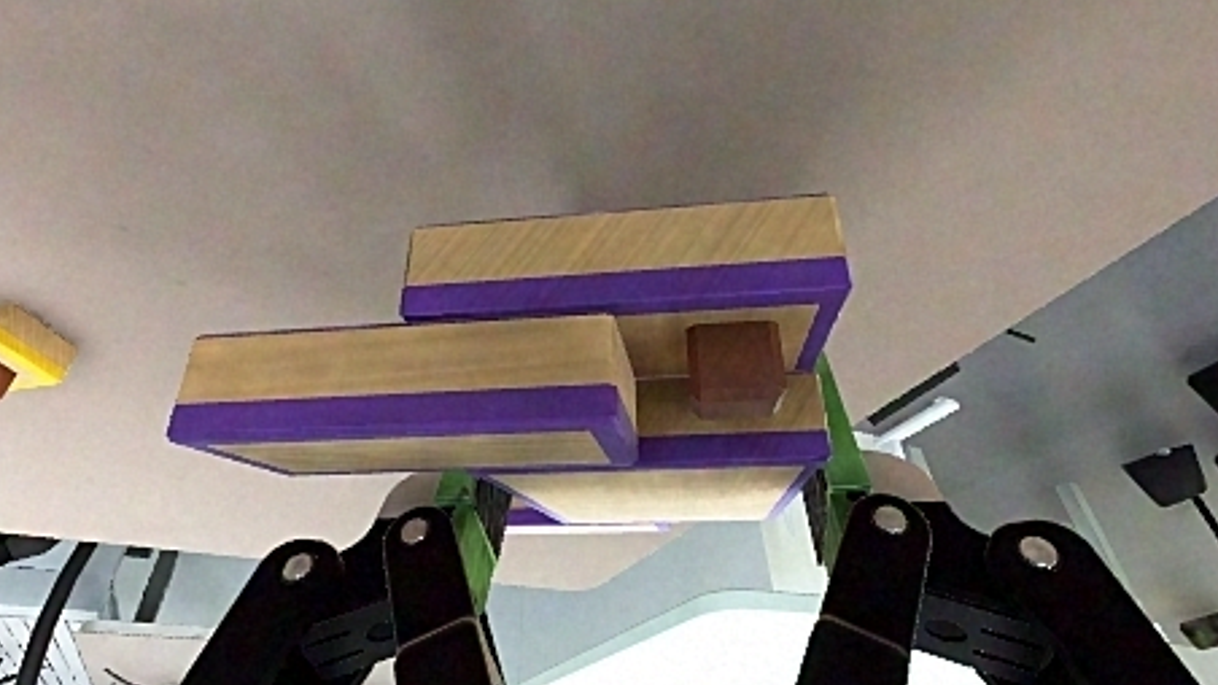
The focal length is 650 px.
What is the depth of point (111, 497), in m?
0.363
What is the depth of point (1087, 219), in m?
0.220
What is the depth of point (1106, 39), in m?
0.170
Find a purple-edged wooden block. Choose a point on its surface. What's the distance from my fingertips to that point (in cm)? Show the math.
Where the fingertips would meet: at (650, 377), depth ≈ 15.3 cm
Purple-edged wooden block: at (362, 413), depth ≈ 8.7 cm
Ahead = object depth - fingertip depth = 8.7 - 15.3 = -6.6 cm
Right of the fingertips ≈ -4.4 cm
Down from the fingertips ≈ -0.7 cm
Straight-line distance = √(ahead² + right² + down²) = √((-6.6)² + (-4.4)² + (-0.7)²) = 8.0 cm
